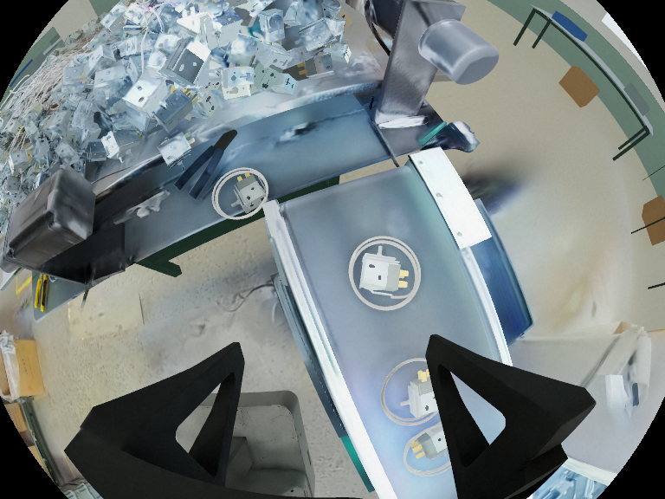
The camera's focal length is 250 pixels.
Please estimate how far the electrical component at (424, 395) lies from the spot at (469, 268). -> 17.0 cm.
distance from camera to the electrical component at (424, 395)? -> 23.6 cm.
the camera and the spot at (342, 283) more than 40 cm apart? (yes/no) -> No.
Where along the depth axis is the dark grey machine at (51, 210), counting from the camera? -> 14.5 cm.
